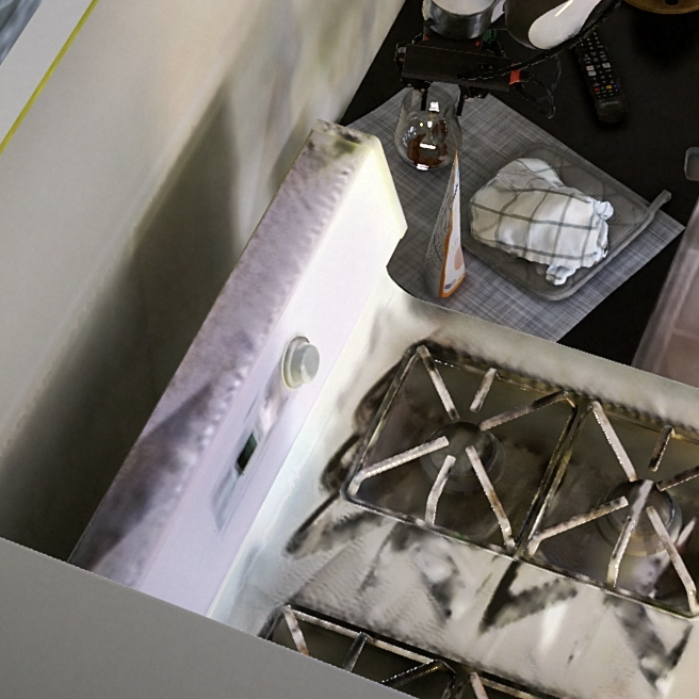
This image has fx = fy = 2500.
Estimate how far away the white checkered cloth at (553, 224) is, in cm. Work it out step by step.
Physical size ≈ 18.3 cm
Opposite edges: (482, 187), (607, 253)
Size in the image = √((607 - 482)² + (253 - 187)²) = 141 px
Depth = focal length × physical size / size in the image = 2500 × 18.3 / 141 = 324.5 cm
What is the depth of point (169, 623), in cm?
205.5
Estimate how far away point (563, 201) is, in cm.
321.0
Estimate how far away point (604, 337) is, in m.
3.20
